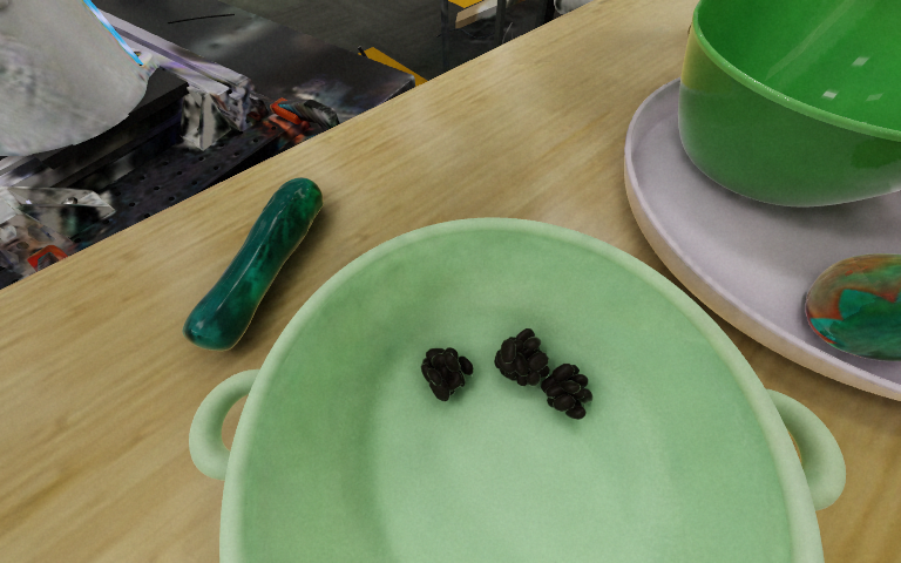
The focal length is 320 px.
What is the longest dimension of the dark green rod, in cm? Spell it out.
Ten centimetres

